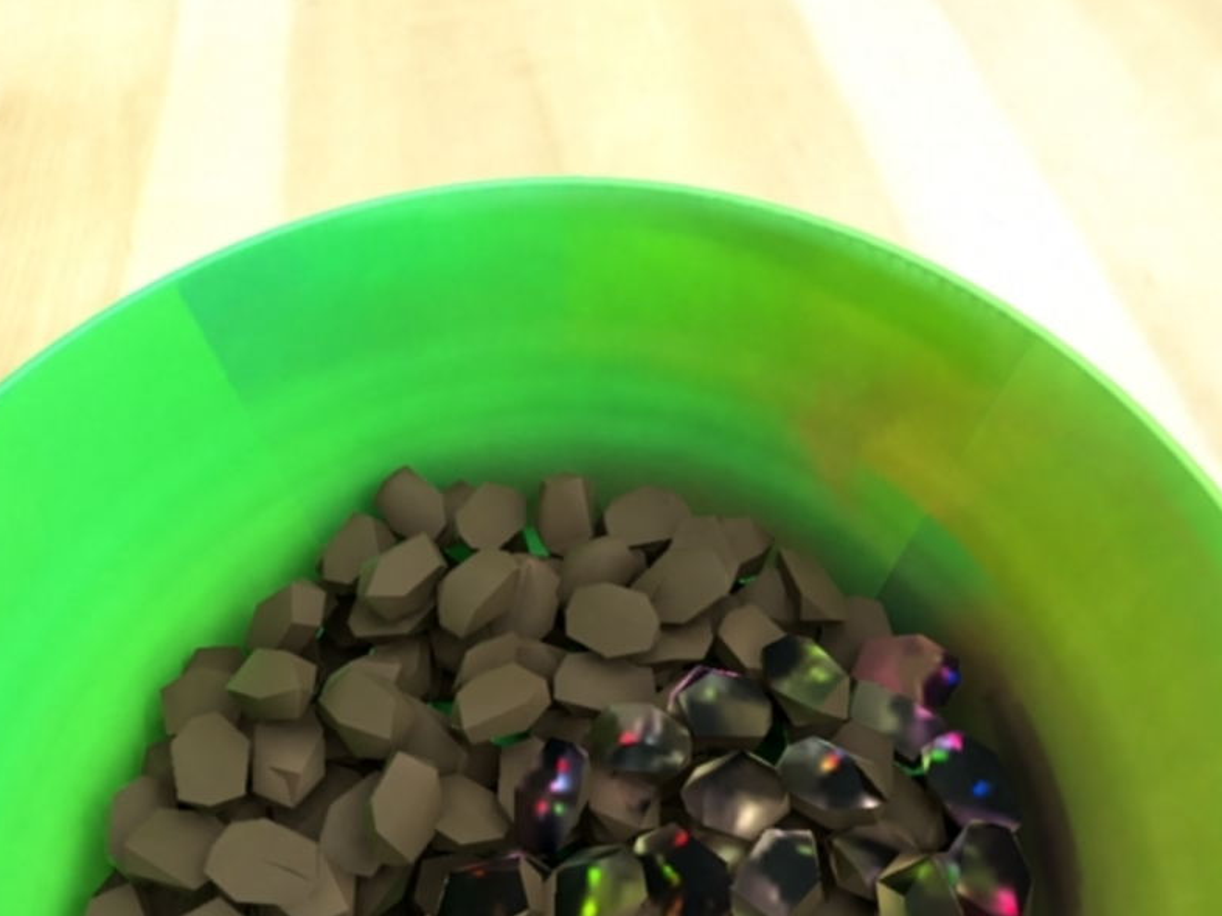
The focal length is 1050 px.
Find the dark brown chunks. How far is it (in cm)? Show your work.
Location: (819, 859)
Edge pixels: (166, 727), (947, 727)
Apparent size = 947 - 166 = 781 px
Physical size ~ 7.8 cm
Distance = focal length * physical size / apparent size = 1050 * 7.8 / 781 = 10.5 cm
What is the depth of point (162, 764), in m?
0.11
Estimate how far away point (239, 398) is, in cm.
11.4
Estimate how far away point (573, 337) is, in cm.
12.1
